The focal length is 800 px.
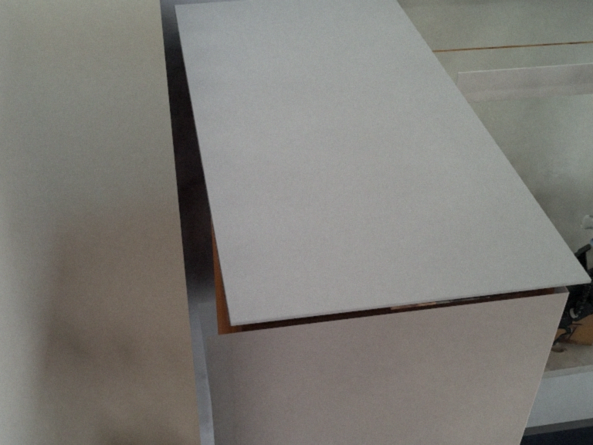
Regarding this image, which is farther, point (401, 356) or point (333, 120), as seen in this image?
point (333, 120)

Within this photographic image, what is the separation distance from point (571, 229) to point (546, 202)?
0.329ft

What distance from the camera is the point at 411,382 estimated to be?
2.433 ft

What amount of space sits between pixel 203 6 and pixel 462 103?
41.0cm

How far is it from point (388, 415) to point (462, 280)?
0.534 ft

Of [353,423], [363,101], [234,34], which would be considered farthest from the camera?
[234,34]

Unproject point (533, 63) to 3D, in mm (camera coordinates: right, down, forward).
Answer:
(380, -255, 1295)

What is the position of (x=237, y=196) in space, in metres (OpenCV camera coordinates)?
(-0.058, -0.025, 0.779)

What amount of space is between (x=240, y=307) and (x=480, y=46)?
0.765 meters

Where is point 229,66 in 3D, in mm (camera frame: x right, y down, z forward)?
(-83, -193, 984)

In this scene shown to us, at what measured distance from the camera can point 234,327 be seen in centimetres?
76.5

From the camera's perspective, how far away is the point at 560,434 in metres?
1.989

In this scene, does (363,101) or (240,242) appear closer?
(240,242)

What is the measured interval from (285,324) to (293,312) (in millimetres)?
34

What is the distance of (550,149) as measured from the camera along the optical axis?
1.413 meters

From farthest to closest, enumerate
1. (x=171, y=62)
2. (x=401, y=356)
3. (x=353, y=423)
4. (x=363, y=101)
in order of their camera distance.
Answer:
1. (x=171, y=62)
2. (x=363, y=101)
3. (x=353, y=423)
4. (x=401, y=356)

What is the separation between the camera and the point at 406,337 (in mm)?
700

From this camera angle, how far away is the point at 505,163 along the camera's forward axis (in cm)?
83.2

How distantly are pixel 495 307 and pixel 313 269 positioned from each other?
0.160 m

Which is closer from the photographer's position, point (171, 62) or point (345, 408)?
point (345, 408)

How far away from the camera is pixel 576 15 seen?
125.4 centimetres

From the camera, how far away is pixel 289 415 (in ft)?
2.422

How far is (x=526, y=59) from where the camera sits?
1288mm
